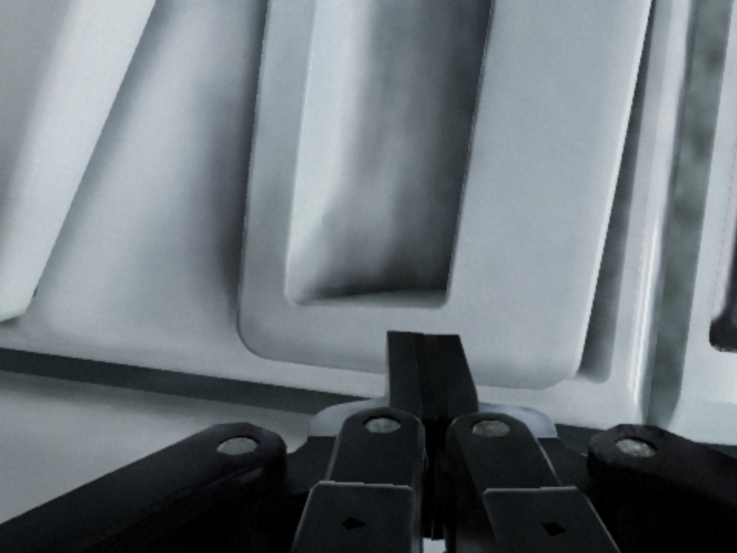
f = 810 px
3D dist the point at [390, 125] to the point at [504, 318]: 6.5cm
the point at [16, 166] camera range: 20.5cm
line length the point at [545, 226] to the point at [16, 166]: 13.4cm
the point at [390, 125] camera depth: 23.1cm
